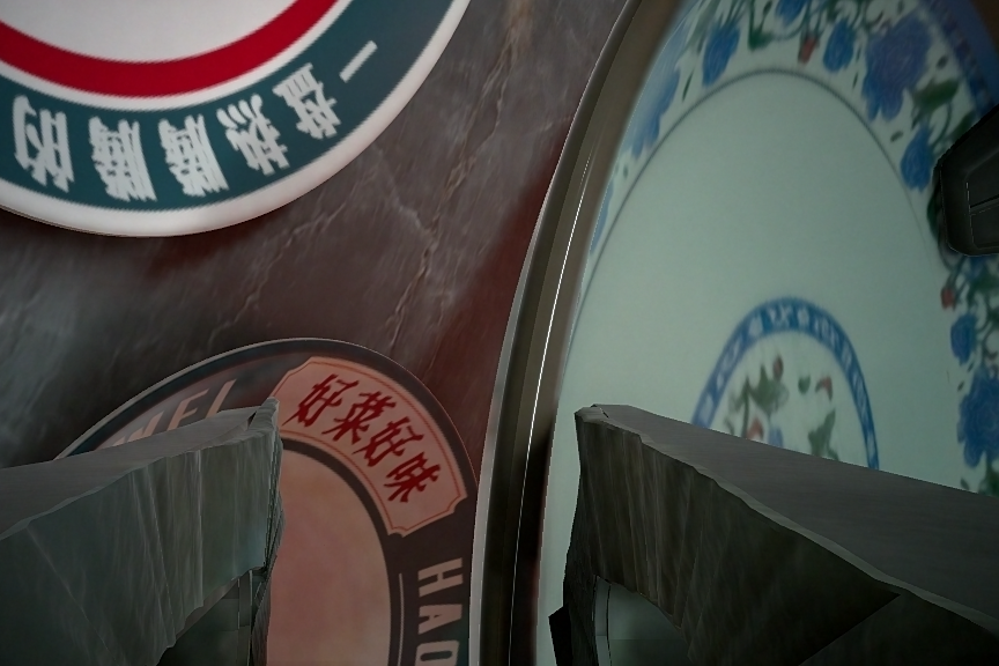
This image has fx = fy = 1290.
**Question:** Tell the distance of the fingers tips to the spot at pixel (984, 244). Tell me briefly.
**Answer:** About 0.112 m straight-line.

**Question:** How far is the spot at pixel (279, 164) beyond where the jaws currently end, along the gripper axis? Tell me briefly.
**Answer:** 0.131 m in the pointing direction.

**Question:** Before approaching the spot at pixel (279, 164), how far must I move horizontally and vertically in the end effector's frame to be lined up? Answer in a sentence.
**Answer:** Shift 0.025 m left and 0.010 m down.

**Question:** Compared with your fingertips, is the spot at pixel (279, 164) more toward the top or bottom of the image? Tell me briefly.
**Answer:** The spot at pixel (279, 164) is closer to the top edge than the fingertips.

